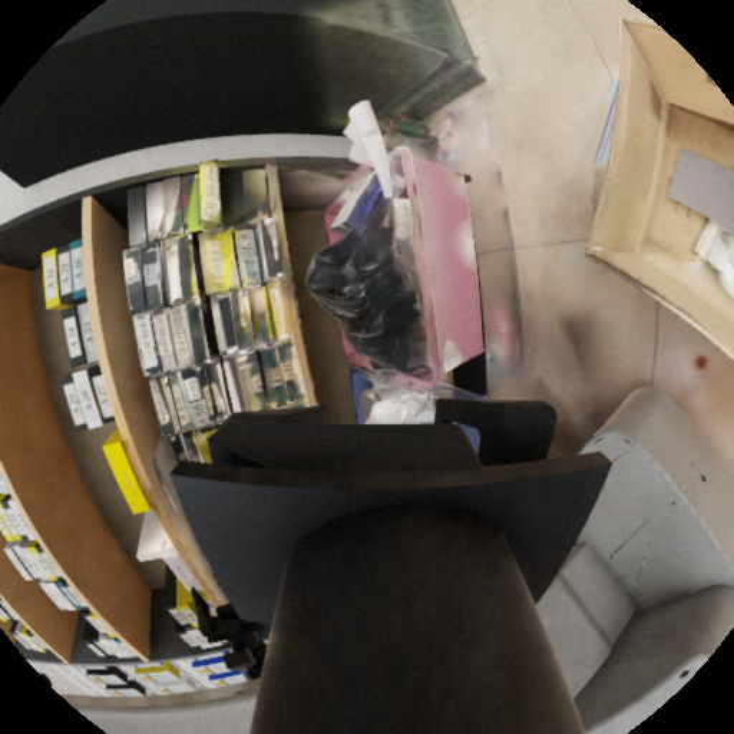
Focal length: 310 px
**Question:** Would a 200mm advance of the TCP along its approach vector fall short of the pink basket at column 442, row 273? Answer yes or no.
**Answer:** yes

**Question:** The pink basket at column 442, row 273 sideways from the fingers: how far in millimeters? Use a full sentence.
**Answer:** Taken left-right from the claw, the pink basket at column 442, row 273 is located 111mm to the right.

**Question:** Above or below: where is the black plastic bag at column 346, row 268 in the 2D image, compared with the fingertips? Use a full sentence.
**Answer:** The black plastic bag at column 346, row 268 appears above the fingertips in the 2D image.

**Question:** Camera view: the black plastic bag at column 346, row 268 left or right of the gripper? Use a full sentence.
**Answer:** Relative to my fingers, the black plastic bag at column 346, row 268 is on my left.

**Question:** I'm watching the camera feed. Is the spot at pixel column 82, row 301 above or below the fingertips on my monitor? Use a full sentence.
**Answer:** The spot at pixel column 82, row 301 appears above the fingertips in the picture.

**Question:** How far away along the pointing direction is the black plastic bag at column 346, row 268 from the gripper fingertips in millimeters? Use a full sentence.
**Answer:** Only counting the approach direction, the black plastic bag at column 346, row 268 is forward of the fingertip plane by 315mm.

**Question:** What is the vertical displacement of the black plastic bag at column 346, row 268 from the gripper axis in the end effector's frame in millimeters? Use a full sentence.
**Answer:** The up/down offset of the black plastic bag at column 346, row 268 from the tool axis, in the end effector's frame, is 82mm up.

